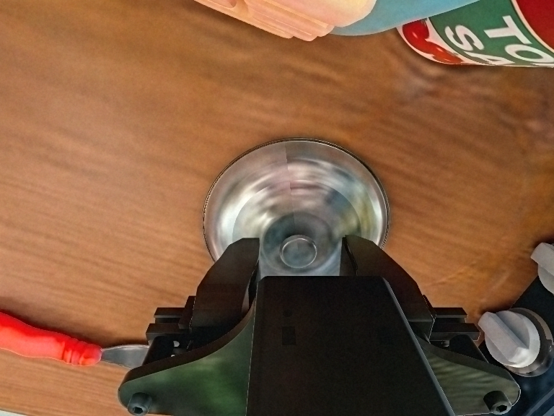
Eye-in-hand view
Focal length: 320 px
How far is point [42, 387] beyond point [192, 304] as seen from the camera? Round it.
11 cm.
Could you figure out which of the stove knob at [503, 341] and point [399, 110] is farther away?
The stove knob at [503, 341].
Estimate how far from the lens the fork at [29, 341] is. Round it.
17 cm.
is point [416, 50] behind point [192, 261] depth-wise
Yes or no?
No.
